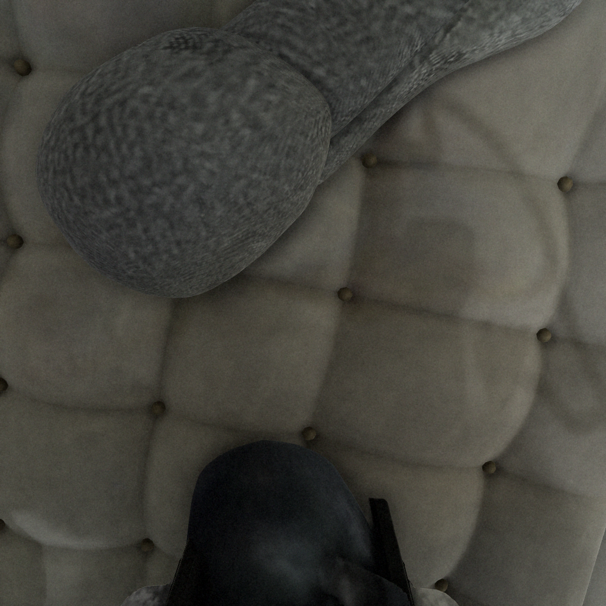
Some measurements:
How far apart are the spot at (318, 520) and the spot at (562, 343) in real space, point to point (cm)? Tell me briefly. It comes to 12.1 cm.
How far apart are the grey speckled socks near (156, 126) and the spot at (489, 5) in real space, point to point (cm)? Tell me briefly. It comes to 10.4 cm.
How far apart are the spot at (10, 134) and the spot at (347, 404) in real space, point to point (cm)? Tell me briefly. It comes to 16.2 cm.
How far apart are the spot at (42, 114) and the spot at (351, 247) in real space, point to point (cm)? Tell me briefly. It comes to 12.0 cm.
